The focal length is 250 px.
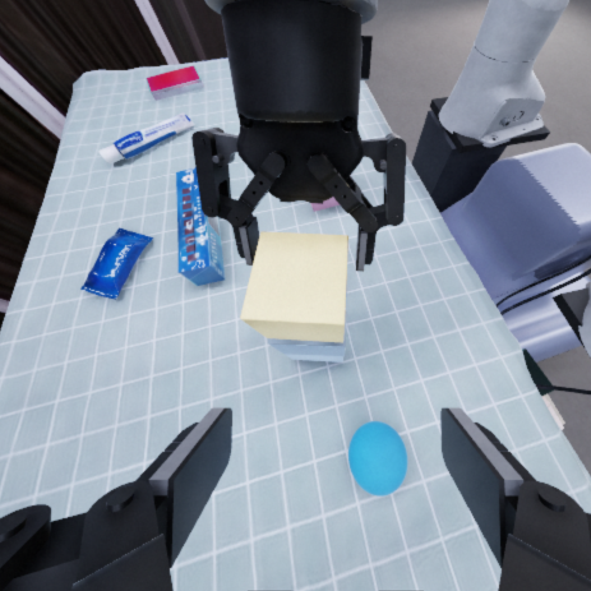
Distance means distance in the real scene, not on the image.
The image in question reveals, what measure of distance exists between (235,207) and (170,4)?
1269 millimetres

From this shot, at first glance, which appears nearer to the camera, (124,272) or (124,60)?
(124,272)

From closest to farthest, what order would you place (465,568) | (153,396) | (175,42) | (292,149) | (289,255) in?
(292,149)
(289,255)
(465,568)
(153,396)
(175,42)

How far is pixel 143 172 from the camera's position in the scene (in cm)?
54.8

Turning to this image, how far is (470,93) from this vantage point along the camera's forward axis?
371mm

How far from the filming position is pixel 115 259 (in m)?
0.446

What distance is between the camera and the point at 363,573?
30.5 cm

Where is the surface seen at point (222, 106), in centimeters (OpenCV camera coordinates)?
(-17.1, -48.3, 59.3)

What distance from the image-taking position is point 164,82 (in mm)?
622

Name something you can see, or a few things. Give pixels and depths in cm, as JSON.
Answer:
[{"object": "blue ball", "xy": [373, 460], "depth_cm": 27.4}, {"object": "long blue box", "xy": [192, 240], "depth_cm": 40.5}, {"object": "blue cube", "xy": [309, 345], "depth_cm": 24.0}, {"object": "yellow cube", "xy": [291, 296], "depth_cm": 18.2}, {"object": "red flat box", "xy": [188, 77], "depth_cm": 61.8}, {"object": "small blue packet", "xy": [120, 267], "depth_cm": 44.6}]

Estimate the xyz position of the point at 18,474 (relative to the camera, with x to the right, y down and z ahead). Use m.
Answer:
(-0.306, 0.190, 0.401)

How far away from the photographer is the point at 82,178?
56.6 cm

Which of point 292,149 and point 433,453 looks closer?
point 292,149

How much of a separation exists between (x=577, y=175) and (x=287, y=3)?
0.592 metres

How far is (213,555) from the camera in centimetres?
33.8

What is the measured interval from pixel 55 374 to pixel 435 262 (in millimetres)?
573

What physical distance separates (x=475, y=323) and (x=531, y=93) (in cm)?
46.1

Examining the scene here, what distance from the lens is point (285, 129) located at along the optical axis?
14.3cm
